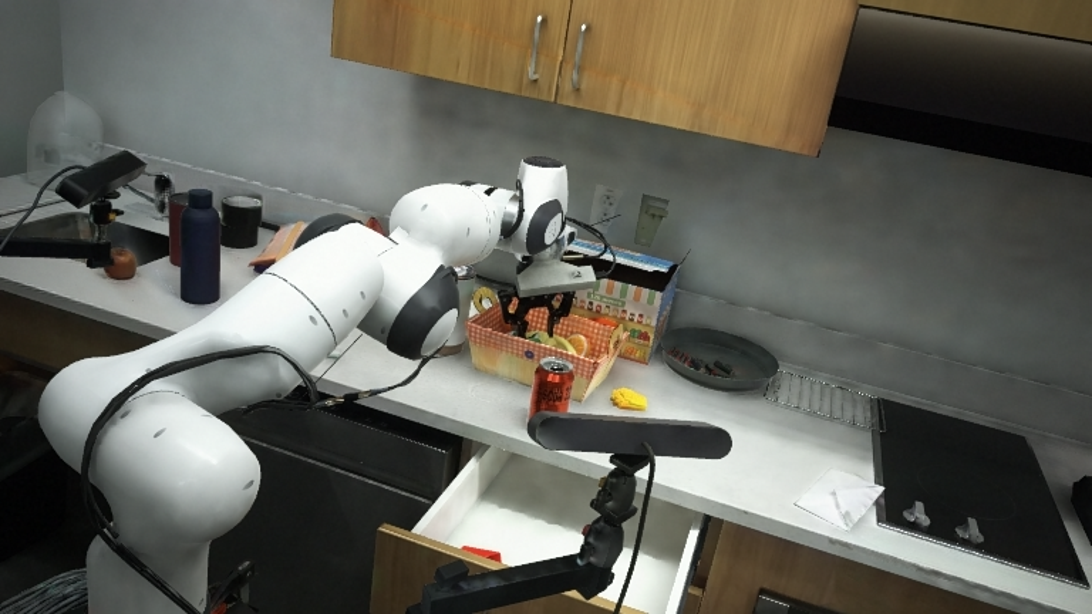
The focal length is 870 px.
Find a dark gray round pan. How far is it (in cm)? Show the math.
Pixel: (693, 343)
Edge pixels: (661, 346), (774, 375)
Span in pixels = √((774 − 661)² + (375 − 346)²) = 117 px
True span ≈ 23.6 cm
Distance = focal length × true span ÷ span in pixels = 870 × 23.6 ÷ 117 = 175.5 cm
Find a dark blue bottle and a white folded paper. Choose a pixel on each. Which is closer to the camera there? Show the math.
Dark blue bottle: at (198, 226), depth ≈ 163.4 cm
White folded paper: at (832, 491), depth ≈ 140.3 cm
Depths: 140.3 < 163.4
Closer: white folded paper
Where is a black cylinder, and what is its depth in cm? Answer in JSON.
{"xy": [239, 218], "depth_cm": 197.8}
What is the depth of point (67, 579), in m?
1.12
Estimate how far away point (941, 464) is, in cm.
153.7
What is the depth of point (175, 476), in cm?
72.9
